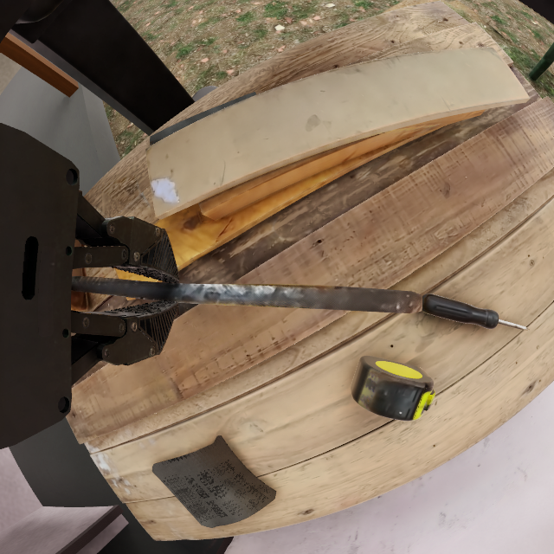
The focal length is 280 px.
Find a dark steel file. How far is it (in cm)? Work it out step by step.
Pixel: (263, 295)
Edge pixels: (246, 306), (247, 284)
Apparent size = sqrt((247 - 246)**2 + (306 - 284)**2) = 22 px
Real size ~ 1.4 cm
Distance from the camera = focal length * real size / apparent size = 280 * 1.4 / 22 = 17.8 cm
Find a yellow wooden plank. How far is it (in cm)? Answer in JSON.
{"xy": [192, 236], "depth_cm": 28.1}
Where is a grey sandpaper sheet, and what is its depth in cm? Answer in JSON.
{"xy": [215, 471], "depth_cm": 28.1}
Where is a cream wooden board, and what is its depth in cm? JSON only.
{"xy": [346, 104], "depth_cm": 21.1}
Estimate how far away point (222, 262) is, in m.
0.290
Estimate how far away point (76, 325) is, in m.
0.087
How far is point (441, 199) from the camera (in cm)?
23.3
